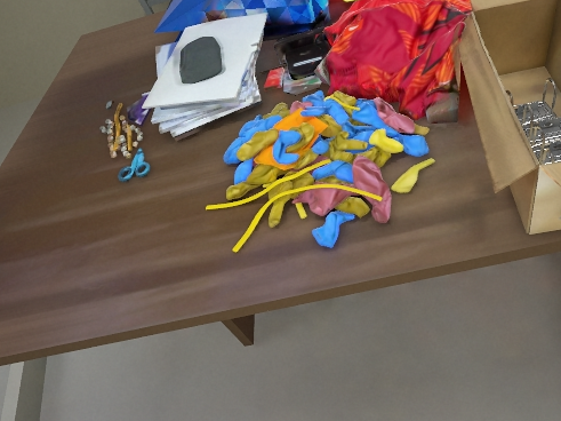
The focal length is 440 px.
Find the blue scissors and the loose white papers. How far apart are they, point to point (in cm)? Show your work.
Blue scissors: at (138, 157), depth ≈ 93.0 cm
Loose white papers: at (219, 93), depth ≈ 90.5 cm
Difference across the image ≈ 22.2 cm
Depth difference = 93.0 - 90.5 = 2.5 cm
Total distance = √(difference across the image² + depth difference²) = √(22.2² + 2.5²) = 22.3 cm
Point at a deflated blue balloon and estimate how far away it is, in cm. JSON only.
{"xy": [345, 169], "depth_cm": 72.4}
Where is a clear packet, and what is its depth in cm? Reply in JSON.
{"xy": [312, 85], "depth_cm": 95.8}
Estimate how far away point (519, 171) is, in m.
0.514
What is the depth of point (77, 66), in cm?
134.7
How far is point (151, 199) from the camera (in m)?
0.843
